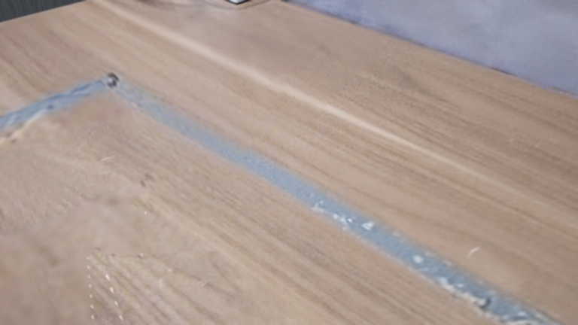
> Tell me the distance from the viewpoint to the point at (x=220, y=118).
Roughly 16.8 inches from the viewpoint.
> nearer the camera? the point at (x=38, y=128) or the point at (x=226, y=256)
It looks like the point at (x=226, y=256) is nearer.
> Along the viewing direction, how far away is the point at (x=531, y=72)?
Its depth is about 19.1 inches.
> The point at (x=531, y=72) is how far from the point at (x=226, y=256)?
Roughly 13.6 inches in a straight line.
